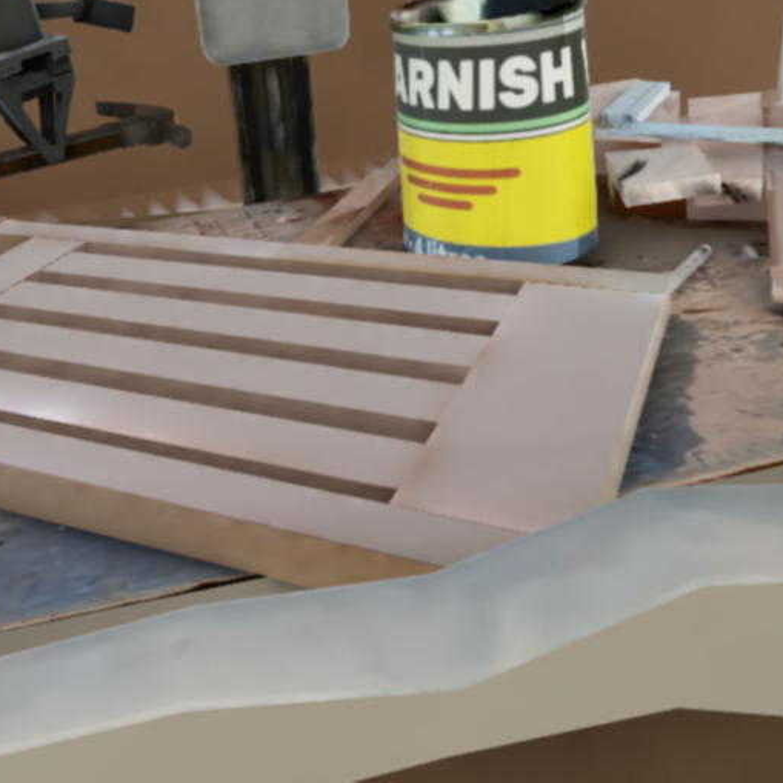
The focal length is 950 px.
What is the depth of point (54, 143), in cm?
82.4
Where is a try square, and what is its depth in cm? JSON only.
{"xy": [639, 108], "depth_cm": 85.6}
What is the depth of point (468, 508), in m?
0.449
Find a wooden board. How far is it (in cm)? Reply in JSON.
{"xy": [600, 140], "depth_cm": 80.8}
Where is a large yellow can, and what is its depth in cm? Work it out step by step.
Location: (496, 146)
Endpoints: (398, 130), (590, 120)
Span in the image = sqrt((590 - 398)^2 + (130 - 120)^2) = 192 px
Actual span: about 15.2 cm
Distance from the camera = focal length * actual span / span in the image = 950 * 15.2 / 192 = 75.2 cm
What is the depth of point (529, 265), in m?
0.697
